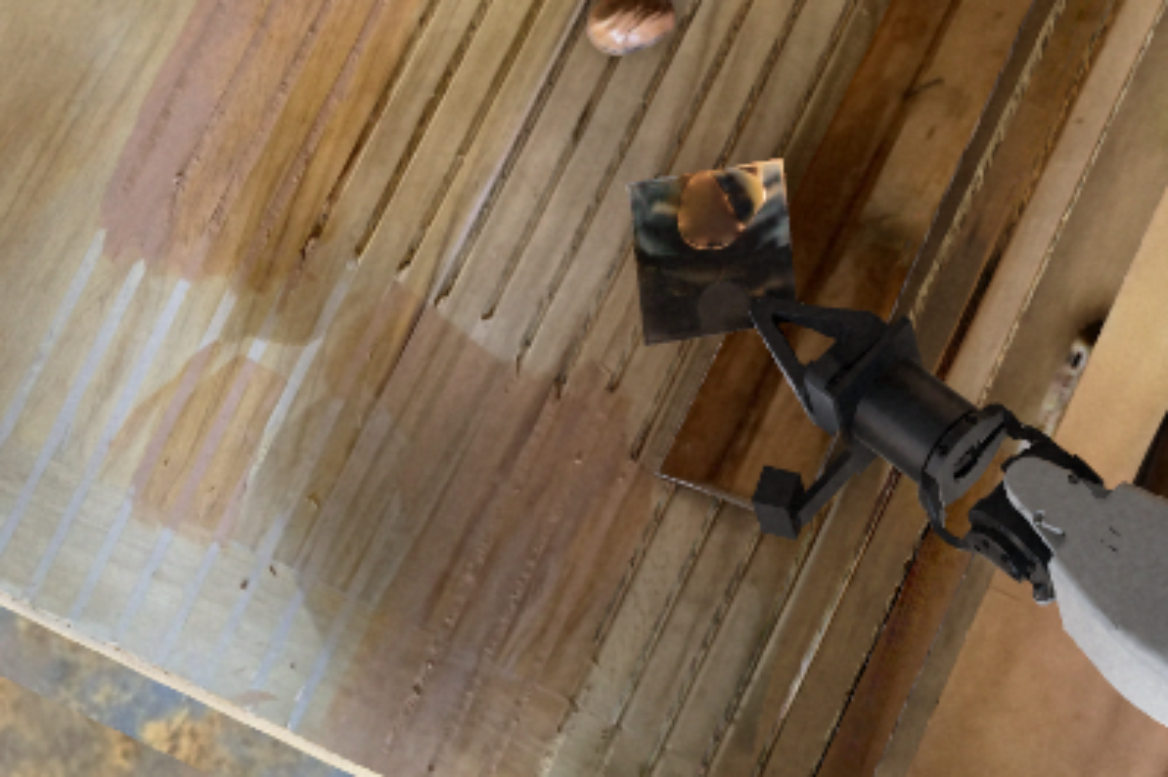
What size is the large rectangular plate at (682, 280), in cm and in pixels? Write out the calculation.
Actual size ≈ 9.4 cm
Opposite edges: (637, 261), (791, 243)
Size in pixels = √((791 − 637)² + (261 − 243)²) = 155 px
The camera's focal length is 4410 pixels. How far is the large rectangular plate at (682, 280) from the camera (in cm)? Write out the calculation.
Distance from the camera = focal length × actual size / size in pixels = 4410 × 9.4 / 155 = 267.4 cm
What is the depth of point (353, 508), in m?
2.69
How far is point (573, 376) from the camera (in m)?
2.72
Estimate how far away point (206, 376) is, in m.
2.72
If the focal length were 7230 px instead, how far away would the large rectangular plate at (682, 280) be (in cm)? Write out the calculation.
Distance from the camera = focal length × actual size / size in pixels = 7230 × 9.4 / 155 = 438.5 cm
